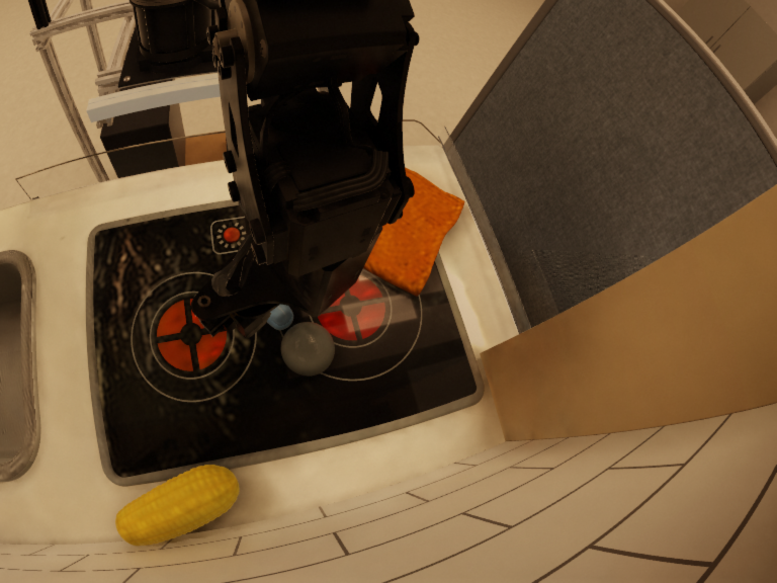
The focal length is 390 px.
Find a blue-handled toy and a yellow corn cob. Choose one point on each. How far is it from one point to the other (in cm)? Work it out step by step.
Blue-handled toy: at (298, 347), depth ≈ 23.4 cm
Yellow corn cob: at (209, 499), depth ≈ 17.6 cm
Offset in the image plane ≈ 9.0 cm
Depth offset = 23.4 − 17.6 = 5.8 cm
Straight-line distance = √(offset in the image plane² + depth offset²) = √(9.0² + 5.8²) = 10.7 cm
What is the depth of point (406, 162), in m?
0.34
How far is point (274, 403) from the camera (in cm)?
23.3
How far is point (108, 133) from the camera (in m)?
0.61
